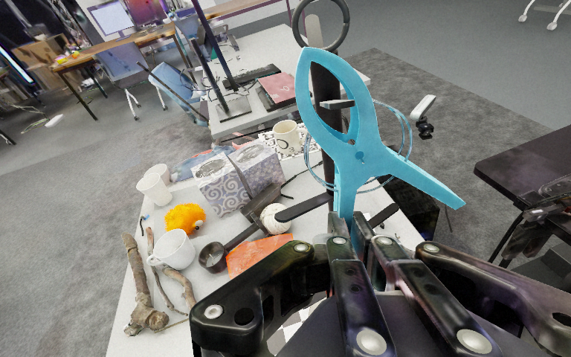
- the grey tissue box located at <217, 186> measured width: 111 mm
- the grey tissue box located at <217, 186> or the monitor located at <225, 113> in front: the grey tissue box
